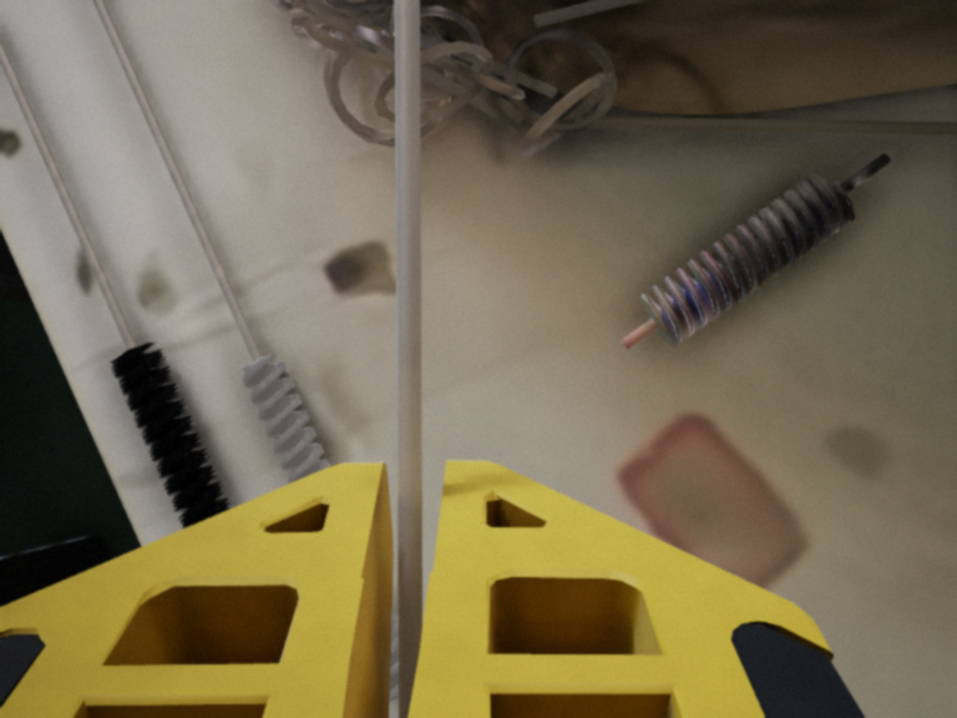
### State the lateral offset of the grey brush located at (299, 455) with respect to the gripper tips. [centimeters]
2.9 centimeters to the left

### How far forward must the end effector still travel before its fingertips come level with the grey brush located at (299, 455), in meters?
about 0.068 meters

